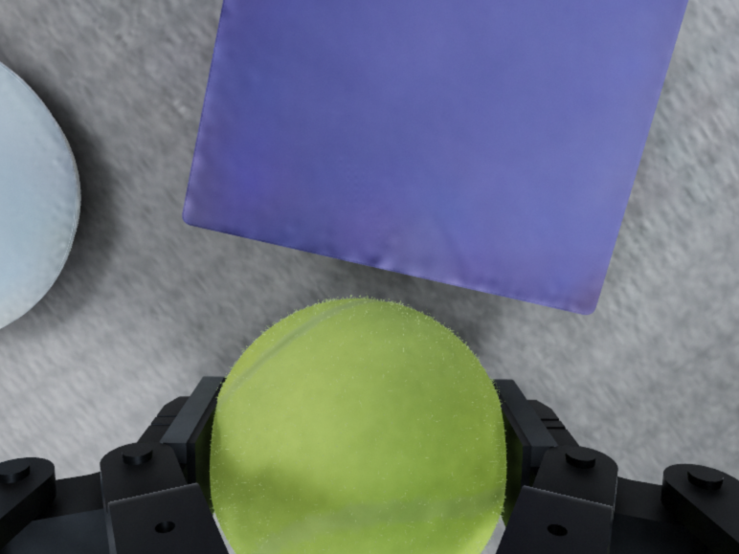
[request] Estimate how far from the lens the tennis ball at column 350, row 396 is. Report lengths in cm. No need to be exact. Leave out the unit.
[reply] 11
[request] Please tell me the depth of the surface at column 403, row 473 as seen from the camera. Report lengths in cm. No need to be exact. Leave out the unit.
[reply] 11
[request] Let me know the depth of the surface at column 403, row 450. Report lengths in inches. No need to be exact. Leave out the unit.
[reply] 4
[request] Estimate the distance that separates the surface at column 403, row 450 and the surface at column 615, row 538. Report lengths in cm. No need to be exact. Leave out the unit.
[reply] 4
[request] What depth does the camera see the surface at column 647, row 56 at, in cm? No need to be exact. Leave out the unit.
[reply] 9
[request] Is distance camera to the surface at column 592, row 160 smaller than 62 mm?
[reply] No
